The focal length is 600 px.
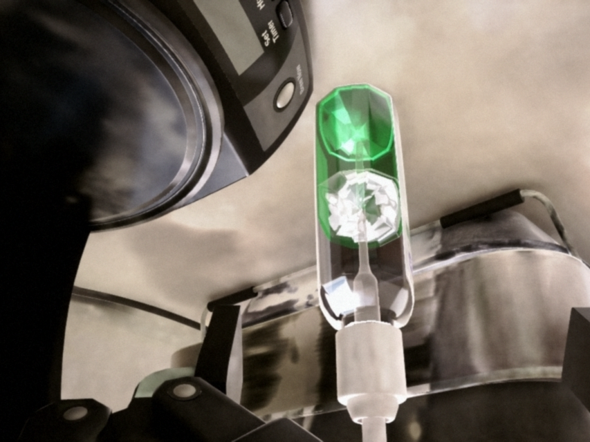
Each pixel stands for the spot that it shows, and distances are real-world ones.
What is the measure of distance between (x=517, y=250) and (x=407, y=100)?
95mm

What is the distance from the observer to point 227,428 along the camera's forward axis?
10.0cm

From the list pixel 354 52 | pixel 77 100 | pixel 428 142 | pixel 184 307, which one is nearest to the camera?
pixel 77 100

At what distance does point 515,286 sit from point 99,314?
0.35m

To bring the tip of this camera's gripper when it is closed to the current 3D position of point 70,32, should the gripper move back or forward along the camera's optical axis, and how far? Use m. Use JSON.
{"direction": "forward", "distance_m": 0.022}

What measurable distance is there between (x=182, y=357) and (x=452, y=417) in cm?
21.3

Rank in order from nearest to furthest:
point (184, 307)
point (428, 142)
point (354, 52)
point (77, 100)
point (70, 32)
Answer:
point (70, 32)
point (77, 100)
point (354, 52)
point (428, 142)
point (184, 307)

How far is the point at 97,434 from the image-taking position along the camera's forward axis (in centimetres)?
10.0

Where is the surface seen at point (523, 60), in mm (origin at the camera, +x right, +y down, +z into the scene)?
(101, -71, 266)

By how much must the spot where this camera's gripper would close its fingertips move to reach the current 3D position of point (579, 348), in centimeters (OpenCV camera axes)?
(4.3, 0.4, -2.0)

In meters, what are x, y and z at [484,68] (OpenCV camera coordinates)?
(0.085, -0.068, 0.270)

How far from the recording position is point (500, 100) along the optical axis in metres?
0.29

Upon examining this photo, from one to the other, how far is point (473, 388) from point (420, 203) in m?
0.12

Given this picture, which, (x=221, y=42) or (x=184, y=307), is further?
(x=184, y=307)

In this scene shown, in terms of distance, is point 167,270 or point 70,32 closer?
point 70,32

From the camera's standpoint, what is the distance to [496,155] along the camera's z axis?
328 millimetres

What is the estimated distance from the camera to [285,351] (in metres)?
0.38

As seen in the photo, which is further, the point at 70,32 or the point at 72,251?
the point at 72,251

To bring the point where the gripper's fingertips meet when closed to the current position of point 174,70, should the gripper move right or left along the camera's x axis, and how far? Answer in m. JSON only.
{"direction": "left", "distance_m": 0.070}

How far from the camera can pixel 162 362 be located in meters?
0.55

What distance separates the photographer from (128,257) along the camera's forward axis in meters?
0.44

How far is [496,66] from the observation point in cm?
26.9

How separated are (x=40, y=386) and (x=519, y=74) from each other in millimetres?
252

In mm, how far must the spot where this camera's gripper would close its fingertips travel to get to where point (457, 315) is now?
147

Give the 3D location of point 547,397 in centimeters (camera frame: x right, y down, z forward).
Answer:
(12.2, 8.5, 29.1)

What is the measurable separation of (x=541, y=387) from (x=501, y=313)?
0.04 meters

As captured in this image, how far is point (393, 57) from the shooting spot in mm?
265
